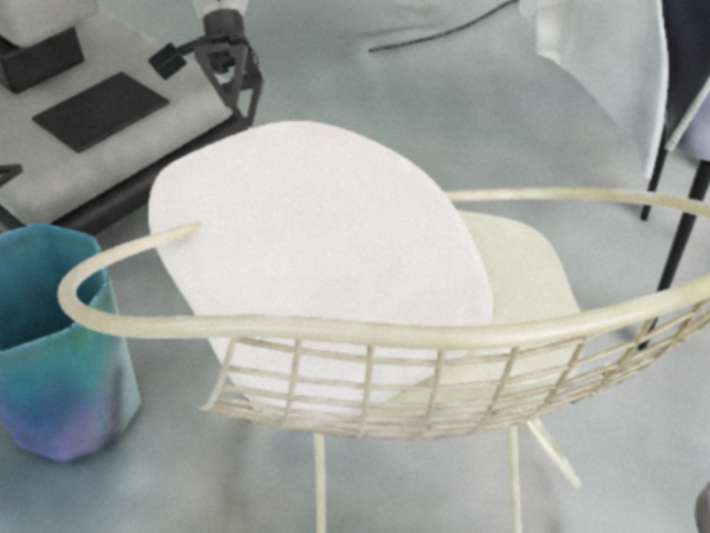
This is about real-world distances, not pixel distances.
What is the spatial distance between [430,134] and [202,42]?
2.477ft

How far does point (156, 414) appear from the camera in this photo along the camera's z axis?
1.300 m

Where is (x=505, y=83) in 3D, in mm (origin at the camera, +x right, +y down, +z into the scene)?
(341, -414, 1900)

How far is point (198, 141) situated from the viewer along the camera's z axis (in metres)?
1.593

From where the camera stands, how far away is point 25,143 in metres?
1.461

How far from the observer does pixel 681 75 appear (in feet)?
3.223

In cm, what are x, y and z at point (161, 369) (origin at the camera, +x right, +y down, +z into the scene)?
(-31.4, 16.7, 136.0)

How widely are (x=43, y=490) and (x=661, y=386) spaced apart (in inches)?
37.08

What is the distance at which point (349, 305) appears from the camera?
78.9 centimetres

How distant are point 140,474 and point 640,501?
71.5 centimetres

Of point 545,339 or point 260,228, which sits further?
point 260,228

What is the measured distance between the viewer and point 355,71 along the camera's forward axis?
76.95 inches

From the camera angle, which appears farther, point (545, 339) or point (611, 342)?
point (611, 342)

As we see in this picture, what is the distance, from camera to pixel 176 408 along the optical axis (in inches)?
51.43

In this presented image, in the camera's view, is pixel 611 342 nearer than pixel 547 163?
Yes

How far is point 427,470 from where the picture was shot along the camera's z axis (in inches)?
47.88

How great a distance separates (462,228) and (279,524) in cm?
54.1
